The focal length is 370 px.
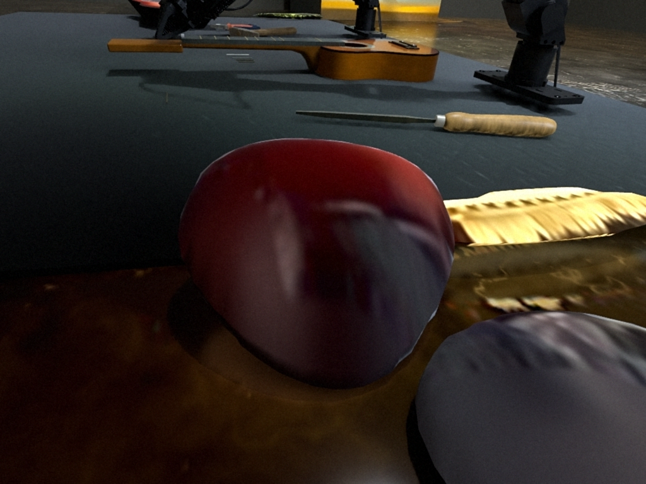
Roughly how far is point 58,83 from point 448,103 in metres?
0.615

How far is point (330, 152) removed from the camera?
0.730ft

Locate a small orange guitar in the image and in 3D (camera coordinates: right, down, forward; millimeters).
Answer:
[350,53], at (50, -343, 673)

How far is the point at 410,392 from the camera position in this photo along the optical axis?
0.180m

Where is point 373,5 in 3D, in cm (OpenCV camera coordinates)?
(15.5, -72.1, 113.2)

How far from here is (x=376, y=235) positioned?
0.196 meters

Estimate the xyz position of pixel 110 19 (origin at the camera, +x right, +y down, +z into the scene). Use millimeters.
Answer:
(-714, -748, 1248)

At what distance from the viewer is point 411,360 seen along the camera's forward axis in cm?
19.6

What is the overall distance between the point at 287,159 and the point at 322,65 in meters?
0.576

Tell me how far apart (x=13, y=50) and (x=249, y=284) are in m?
0.929

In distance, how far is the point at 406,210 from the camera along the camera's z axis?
0.694ft

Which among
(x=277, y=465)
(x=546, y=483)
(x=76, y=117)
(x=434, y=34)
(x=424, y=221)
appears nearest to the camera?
(x=546, y=483)

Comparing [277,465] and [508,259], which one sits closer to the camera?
[277,465]

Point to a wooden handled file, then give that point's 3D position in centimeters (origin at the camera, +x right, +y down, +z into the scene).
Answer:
(500,125), at (22.8, -14.9, 47.6)

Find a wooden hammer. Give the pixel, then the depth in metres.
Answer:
[245,33], 1.045 metres

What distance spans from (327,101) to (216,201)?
434 mm

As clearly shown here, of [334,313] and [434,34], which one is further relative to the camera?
[434,34]

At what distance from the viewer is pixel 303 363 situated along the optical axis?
16.7cm

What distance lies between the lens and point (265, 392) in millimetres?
176

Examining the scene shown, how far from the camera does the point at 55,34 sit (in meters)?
0.935
